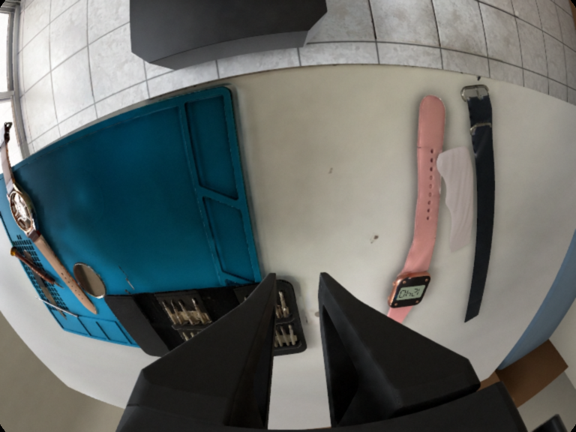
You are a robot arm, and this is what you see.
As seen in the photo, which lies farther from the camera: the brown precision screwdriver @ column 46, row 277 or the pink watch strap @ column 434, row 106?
brown precision screwdriver
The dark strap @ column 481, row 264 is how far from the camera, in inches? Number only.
8
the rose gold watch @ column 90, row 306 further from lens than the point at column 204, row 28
nope
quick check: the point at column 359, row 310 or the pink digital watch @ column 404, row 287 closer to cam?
point at column 359, row 310
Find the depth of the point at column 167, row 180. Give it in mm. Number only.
153
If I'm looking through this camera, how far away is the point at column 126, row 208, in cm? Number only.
16
